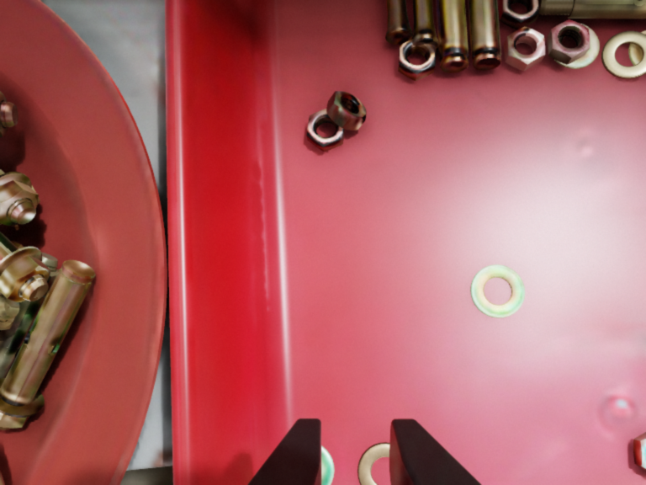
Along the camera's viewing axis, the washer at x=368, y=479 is 0.17 metres out.
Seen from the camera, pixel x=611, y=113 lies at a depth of 0.19 metres.
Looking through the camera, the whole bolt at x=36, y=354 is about 0.17 metres away.
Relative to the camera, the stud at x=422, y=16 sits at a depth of 0.20 metres.
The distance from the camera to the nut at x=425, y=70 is 0.20 metres.
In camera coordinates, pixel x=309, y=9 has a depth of 0.21 metres.
